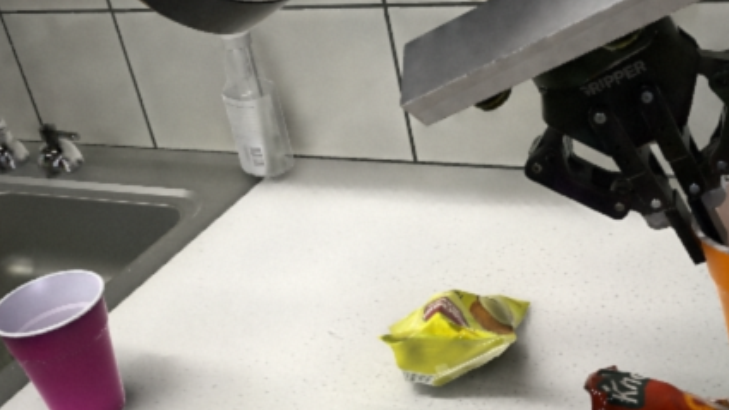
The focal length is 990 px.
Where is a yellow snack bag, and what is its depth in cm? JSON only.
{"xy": [479, 326], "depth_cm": 82.5}
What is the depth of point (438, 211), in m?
1.102
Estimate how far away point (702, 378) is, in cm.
79.4
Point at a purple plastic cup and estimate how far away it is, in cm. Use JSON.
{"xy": [30, 326], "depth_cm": 85.1}
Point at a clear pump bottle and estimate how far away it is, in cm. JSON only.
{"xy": [247, 76], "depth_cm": 118.0}
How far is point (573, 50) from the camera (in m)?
0.387
